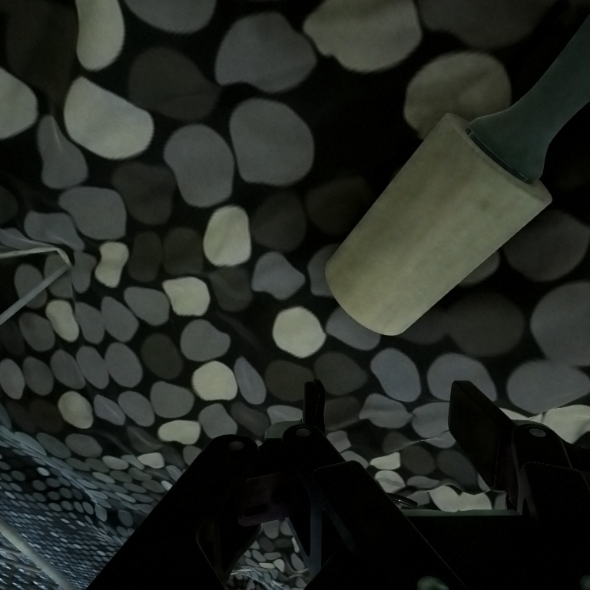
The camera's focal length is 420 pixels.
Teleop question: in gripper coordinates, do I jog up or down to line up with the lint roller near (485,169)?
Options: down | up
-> up
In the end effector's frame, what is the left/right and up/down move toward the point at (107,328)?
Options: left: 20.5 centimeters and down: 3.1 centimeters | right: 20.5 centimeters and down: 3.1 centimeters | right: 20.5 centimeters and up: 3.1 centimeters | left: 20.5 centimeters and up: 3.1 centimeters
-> left: 20.5 centimeters and down: 3.1 centimeters
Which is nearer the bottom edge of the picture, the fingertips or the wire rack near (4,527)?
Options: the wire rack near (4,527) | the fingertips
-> the wire rack near (4,527)
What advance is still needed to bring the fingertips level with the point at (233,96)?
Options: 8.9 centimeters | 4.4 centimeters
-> 8.9 centimeters
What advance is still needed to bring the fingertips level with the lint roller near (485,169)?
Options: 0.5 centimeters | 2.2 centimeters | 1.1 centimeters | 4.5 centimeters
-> 2.2 centimeters
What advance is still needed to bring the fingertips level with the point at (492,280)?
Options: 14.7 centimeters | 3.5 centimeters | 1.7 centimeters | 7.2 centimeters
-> 7.2 centimeters
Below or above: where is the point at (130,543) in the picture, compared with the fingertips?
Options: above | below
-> below
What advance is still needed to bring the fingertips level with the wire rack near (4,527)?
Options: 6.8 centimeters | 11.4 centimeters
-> 11.4 centimeters
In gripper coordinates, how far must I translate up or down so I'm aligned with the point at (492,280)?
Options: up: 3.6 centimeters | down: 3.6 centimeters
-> up: 3.6 centimeters
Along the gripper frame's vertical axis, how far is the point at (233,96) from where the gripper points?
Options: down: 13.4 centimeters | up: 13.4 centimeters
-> up: 13.4 centimeters
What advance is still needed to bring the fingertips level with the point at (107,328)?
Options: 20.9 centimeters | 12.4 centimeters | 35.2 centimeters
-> 20.9 centimeters
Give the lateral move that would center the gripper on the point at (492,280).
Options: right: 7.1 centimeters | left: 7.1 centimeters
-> right: 7.1 centimeters
